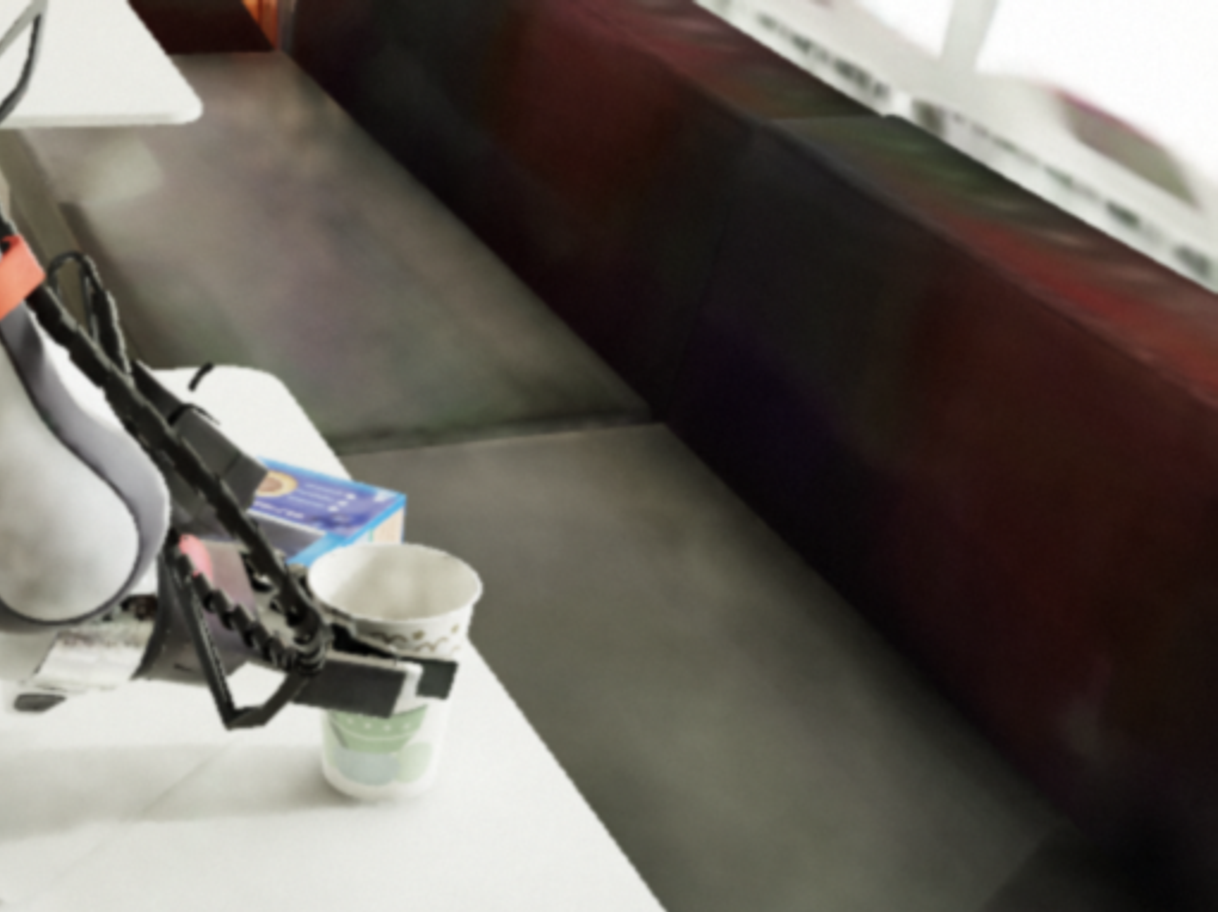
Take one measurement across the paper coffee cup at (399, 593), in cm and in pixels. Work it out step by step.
Actual size ≈ 8.8 cm
Edge pixels: (308, 568), (470, 614)
Size in the image = √((470 − 308)² + (614 − 568)²) = 168 px
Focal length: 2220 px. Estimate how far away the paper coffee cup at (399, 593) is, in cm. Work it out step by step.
Distance from the camera = focal length × actual size / size in the image = 2220 × 8.8 / 168 = 116.3 cm
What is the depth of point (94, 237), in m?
2.658
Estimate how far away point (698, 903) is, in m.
1.534
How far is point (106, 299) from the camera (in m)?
1.075
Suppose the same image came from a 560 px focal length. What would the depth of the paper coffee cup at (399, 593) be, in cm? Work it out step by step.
Distance from the camera = focal length × actual size / size in the image = 560 × 8.8 / 168 = 29.3 cm
